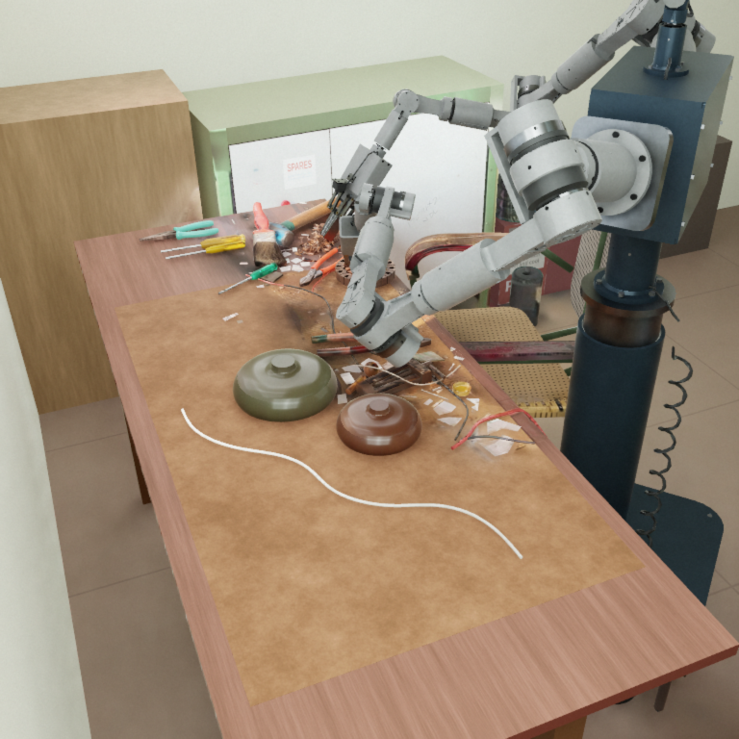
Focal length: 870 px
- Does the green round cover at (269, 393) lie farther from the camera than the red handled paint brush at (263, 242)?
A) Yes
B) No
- B
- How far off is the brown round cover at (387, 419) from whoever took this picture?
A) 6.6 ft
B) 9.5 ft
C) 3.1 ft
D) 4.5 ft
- D
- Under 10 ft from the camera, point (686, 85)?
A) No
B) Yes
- B
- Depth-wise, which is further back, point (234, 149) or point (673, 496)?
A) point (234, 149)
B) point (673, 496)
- A
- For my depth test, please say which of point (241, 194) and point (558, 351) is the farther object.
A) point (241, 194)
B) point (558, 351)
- A
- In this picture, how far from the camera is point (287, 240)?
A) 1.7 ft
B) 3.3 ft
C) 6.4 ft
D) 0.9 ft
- C
